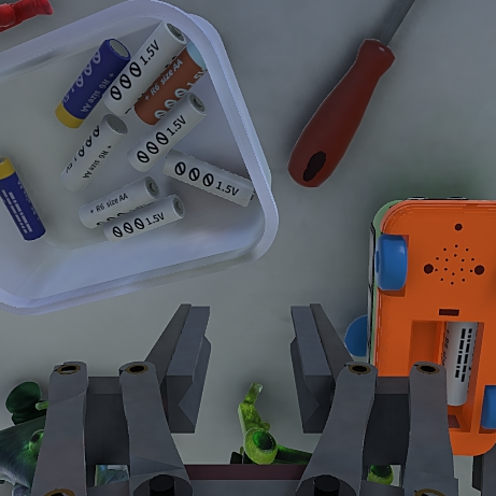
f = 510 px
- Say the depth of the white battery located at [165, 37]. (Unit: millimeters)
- 228 millimeters
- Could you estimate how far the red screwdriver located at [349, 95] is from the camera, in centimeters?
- 23.2 centimeters
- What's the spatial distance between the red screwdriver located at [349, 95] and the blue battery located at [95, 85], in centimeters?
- 12.1 centimeters
